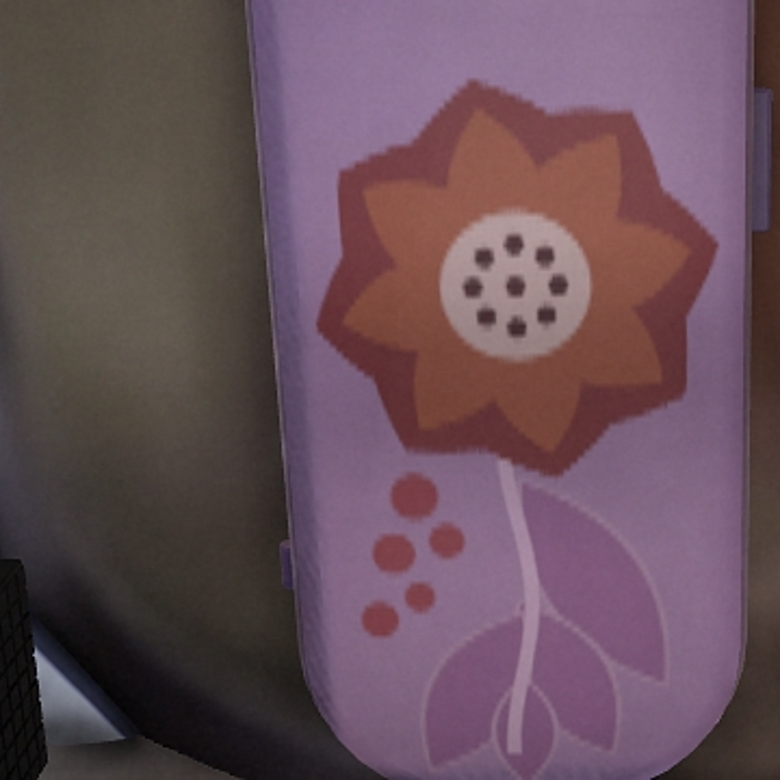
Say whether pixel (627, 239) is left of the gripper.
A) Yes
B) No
B)
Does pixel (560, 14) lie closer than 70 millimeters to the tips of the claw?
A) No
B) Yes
A)
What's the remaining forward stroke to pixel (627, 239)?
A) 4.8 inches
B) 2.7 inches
A)
